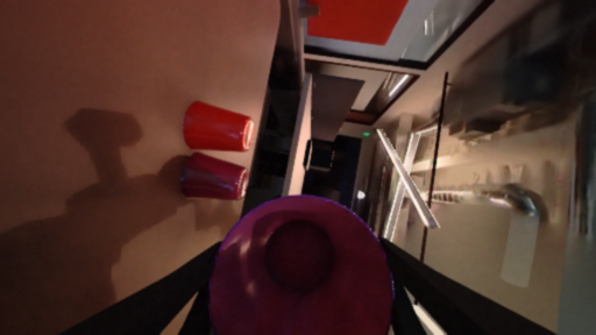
is the camera less than 70 cm away from the crimson cup at x=220, y=184
1) No
2) Yes
2) Yes
how far between the red cup at x=234, y=134 and the crimson cup at x=220, y=184
1) 14 cm
2) 8 cm
2) 8 cm
Looking at this photo, is the red cup at x=234, y=134 farther from the camera than the surface at x=399, y=332?
1) No
2) Yes
2) Yes
How far is the surface at x=132, y=212 to the surface at x=146, y=226?
1) 6 cm
2) 3 cm
3) 9 cm
2) 3 cm
How far is the surface at x=179, y=249 from where the picture was taken?
1) 35 cm
2) 18 cm
3) 9 cm
4) 71 cm
1) 35 cm
